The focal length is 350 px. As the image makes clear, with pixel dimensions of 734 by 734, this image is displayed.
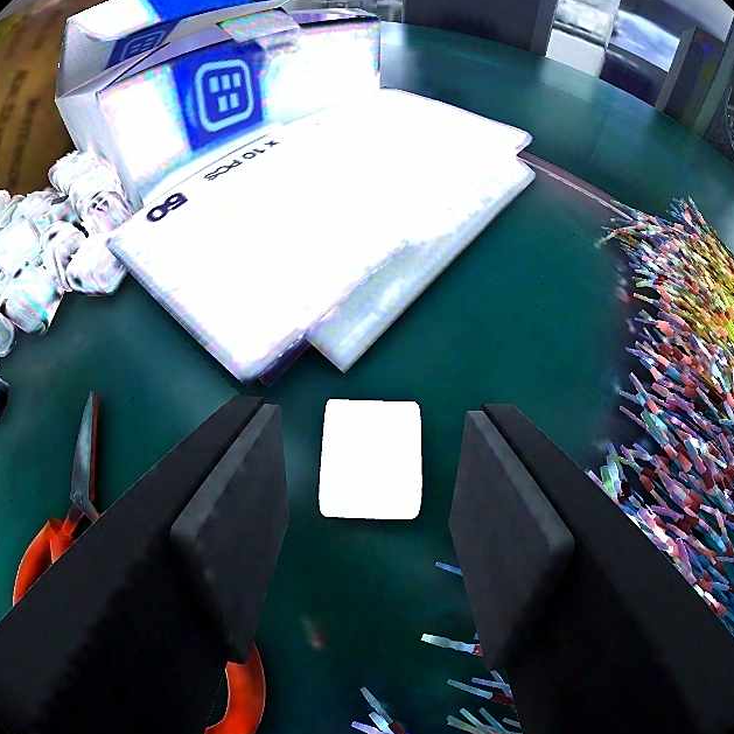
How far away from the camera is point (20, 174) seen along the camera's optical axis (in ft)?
0.440

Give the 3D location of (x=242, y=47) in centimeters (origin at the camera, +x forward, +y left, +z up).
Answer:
(11.1, 5.9, 15.1)

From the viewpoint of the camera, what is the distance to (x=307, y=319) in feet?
0.318

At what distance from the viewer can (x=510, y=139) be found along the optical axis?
165 millimetres

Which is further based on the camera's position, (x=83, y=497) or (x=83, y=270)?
(x=83, y=270)

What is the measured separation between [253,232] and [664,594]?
13.6 centimetres

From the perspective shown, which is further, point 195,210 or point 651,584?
point 195,210

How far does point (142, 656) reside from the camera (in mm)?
19

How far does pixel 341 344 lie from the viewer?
106 millimetres

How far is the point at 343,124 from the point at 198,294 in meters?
0.136

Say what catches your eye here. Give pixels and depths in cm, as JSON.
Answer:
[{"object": "white connector shell", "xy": [88, 275], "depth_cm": 11.1}, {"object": "white box", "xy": [188, 110], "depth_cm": 11.7}, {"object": "white plastic block", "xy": [378, 476], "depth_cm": 7.6}]

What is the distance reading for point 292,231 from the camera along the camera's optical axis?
11.6 centimetres

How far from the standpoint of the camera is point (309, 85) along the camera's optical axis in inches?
6.16

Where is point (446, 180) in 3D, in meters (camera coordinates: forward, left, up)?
(0.136, -0.034, 0.081)

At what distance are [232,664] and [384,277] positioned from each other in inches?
4.84

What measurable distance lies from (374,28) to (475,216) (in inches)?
6.15

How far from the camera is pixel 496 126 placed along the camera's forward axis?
0.572 ft

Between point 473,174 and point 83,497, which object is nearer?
point 83,497
